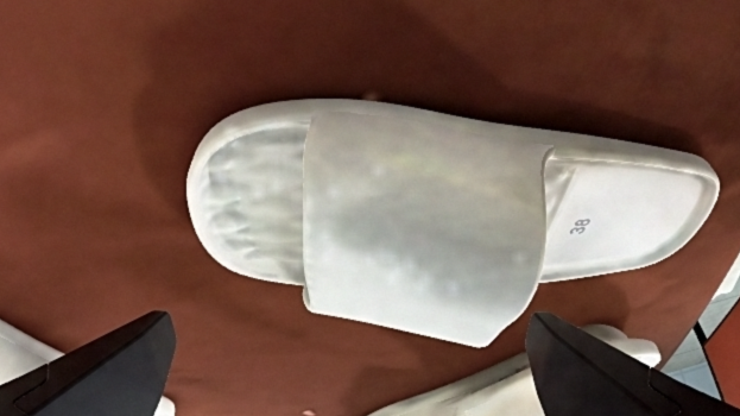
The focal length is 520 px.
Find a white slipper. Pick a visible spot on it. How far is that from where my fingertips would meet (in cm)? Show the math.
Where the fingertips would meet: pixel (349, 326), depth ≈ 11.9 cm
White slipper: pixel (412, 215), depth ≈ 14.5 cm
Forward = object depth - fingertip depth = 14.5 - 11.9 = 2.6 cm
Right of the fingertips ≈ 1.7 cm
Down from the fingertips ≈ -2.6 cm
Straight-line distance = √(forward² + right² + down²) = √(2.6² + 1.7² + (-2.6)²) = 4.1 cm
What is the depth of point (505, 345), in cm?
33.0
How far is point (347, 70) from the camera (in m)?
0.162
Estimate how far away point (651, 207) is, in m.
0.214
